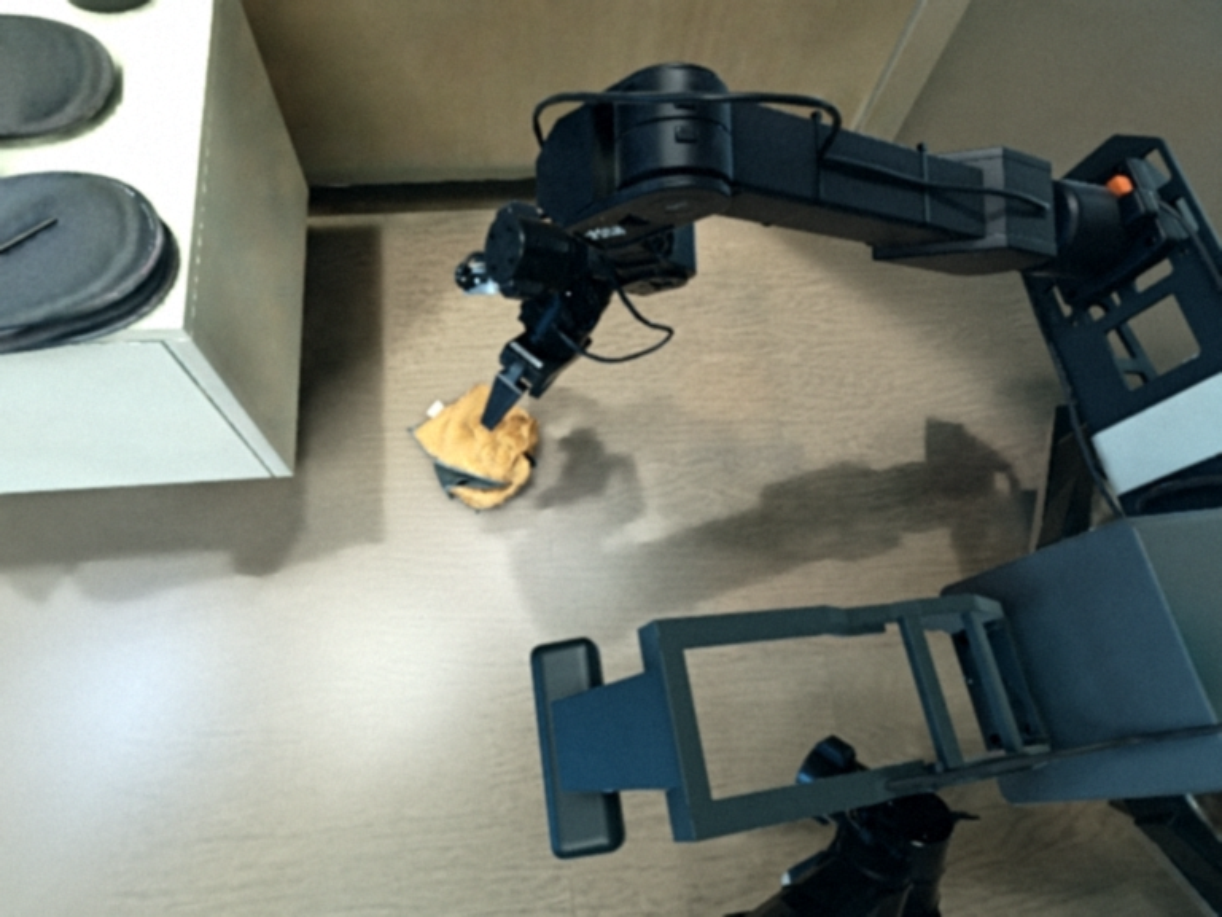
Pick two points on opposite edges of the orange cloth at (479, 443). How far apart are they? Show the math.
Real size ~ 12.7 cm
Endpoints: (437, 478), (523, 409)
Apparent size = sqrt((523 - 437)**2 + (478 - 409)**2) = 110 px
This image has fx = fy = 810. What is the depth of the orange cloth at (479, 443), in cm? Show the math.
Distance = focal length * real size / apparent size = 810 * 12.7 / 110 = 93.5 cm
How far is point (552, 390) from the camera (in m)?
1.00
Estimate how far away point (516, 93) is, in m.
0.92
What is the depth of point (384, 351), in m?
1.00
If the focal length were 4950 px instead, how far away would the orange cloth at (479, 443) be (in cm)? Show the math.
Distance = focal length * real size / apparent size = 4950 * 12.7 / 110 = 571.5 cm
